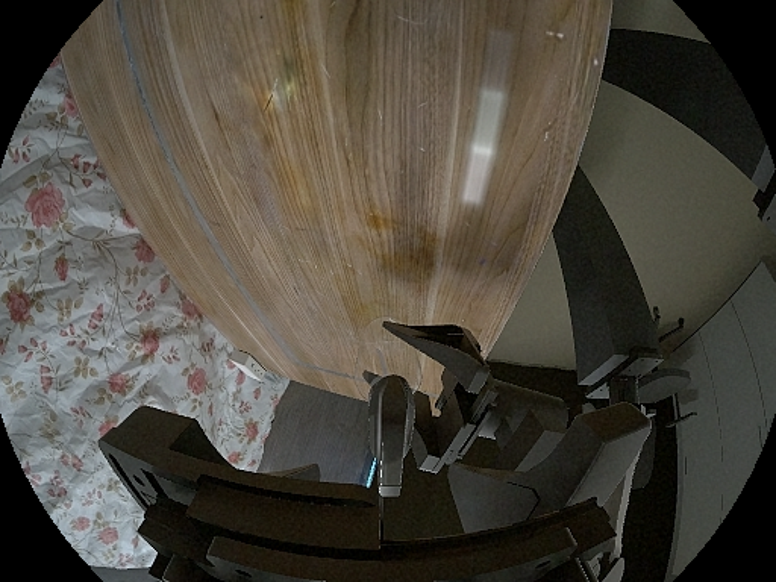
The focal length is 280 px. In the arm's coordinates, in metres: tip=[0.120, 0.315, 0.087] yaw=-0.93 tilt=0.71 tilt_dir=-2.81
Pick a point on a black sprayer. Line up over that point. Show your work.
Black sprayer: at (399, 414)
Going straight down, the gripper lands at: (395, 427)
Offset right in the image ≈ 0.000 m
Offset up in the image ≈ 0.003 m
Image right, in the arm's axes = (cos(yaw), sin(yaw)) = (cos(-0.93), sin(-0.93)) = (0.598, -0.802)
Image up, in the arm's axes = (-sin(yaw), cos(yaw)) = (0.802, 0.598)
Move = offset right × image right + offset up × image up = 0.000 × (0.598, -0.802) + 0.003 × (0.802, 0.598) = (0.002, 0.002) m
Goal = tip + move = (0.120, 0.315) + (0.002, 0.002) = (0.122, 0.317) m
Distance to move = √(0.002² + 0.002²) = 0.003 m
Lined up to begin with (within 0.02 m)? 0.003 < 0.02, so yes
